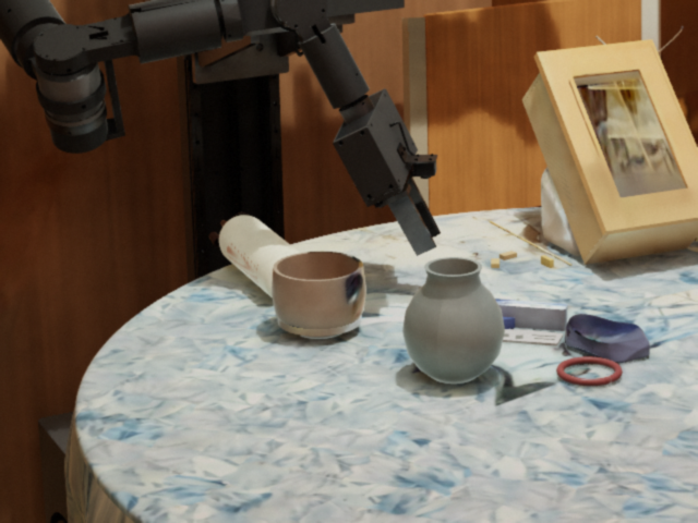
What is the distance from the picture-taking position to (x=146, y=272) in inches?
121.87

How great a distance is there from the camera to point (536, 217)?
2.567 meters

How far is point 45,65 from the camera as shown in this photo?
2.175m

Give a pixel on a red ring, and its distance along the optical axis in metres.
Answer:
(592,360), 2.085 metres

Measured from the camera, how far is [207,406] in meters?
2.006

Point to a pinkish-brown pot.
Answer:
[309, 292]

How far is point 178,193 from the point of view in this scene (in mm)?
3082

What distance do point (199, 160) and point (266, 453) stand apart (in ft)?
3.154

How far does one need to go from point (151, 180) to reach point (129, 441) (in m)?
1.167

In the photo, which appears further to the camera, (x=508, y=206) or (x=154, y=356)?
(x=508, y=206)

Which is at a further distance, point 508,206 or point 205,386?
point 508,206

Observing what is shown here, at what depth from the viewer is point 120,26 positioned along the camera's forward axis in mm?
2199

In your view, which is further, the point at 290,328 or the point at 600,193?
the point at 600,193

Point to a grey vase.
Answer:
(435,321)

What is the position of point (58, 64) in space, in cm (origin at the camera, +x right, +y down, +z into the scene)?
(-31.8, -21.5, 216.8)

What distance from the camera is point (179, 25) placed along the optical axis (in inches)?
85.82

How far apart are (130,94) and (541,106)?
0.806 m

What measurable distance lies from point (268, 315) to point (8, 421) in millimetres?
933

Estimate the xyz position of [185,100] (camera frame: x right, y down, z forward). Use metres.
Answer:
(-0.228, -0.225, 2.769)

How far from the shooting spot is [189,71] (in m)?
2.745
